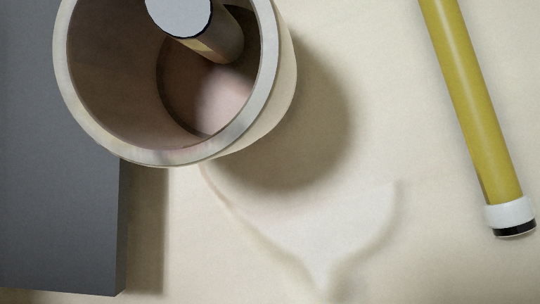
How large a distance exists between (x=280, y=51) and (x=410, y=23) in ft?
0.425

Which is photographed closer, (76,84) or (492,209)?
(76,84)

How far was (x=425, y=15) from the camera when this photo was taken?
28.4 centimetres

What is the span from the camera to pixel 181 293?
0.320 meters

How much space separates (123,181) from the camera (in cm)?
28.1

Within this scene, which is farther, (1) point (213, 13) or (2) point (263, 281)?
(2) point (263, 281)

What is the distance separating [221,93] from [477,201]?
0.158 meters

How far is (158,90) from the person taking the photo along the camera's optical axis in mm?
311

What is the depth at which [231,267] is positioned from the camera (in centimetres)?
31.6

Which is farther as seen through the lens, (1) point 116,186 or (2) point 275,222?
(2) point 275,222

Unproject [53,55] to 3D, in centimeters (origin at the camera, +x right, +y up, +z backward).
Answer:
(-8.5, 3.8, -20.9)

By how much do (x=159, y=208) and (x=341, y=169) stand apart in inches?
4.37

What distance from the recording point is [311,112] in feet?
1.006

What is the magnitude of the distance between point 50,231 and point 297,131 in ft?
0.476

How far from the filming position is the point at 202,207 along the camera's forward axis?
317 millimetres

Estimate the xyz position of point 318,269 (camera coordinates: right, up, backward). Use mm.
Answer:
(29, -69, -310)

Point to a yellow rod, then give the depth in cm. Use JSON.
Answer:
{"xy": [510, 219], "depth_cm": 27.2}

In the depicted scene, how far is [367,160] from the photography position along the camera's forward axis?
0.997 ft
